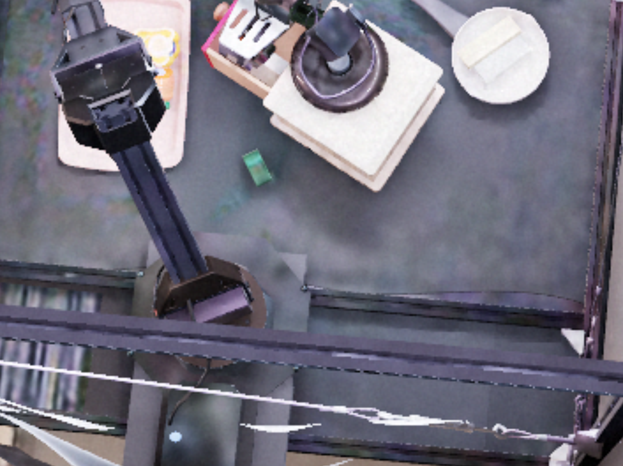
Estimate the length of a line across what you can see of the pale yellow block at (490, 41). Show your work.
Real span: about 7.7 cm
Edges: (462, 61), (515, 24)
Span in the image = sqrt((515 - 462)^2 + (61 - 24)^2) = 65 px
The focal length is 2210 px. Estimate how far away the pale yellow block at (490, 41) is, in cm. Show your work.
Depth = focal length * real span / span in the image = 2210 * 7.7 / 65 = 261.8 cm
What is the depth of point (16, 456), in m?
2.853
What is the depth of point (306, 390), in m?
2.601
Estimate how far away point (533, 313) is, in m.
2.604
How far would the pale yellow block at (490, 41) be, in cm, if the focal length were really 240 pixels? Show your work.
Depth = focal length * real span / span in the image = 240 * 7.7 / 65 = 28.4 cm
